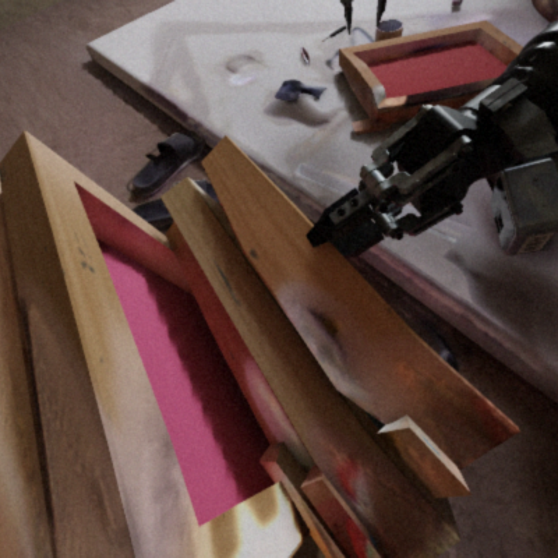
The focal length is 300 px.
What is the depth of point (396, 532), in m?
0.16
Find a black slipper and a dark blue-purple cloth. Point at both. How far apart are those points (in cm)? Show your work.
Black slipper: pixel (161, 170), depth ≈ 93.2 cm
Dark blue-purple cloth: pixel (296, 87), depth ≈ 94.3 cm
Offset across the image ≈ 49.8 cm
Depth offset = 94.3 - 93.2 = 1.1 cm
Straight-line distance = √(offset across the image² + depth offset²) = √(49.8² + 1.1²) = 49.8 cm
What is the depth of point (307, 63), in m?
1.00
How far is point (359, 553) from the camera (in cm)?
15.6
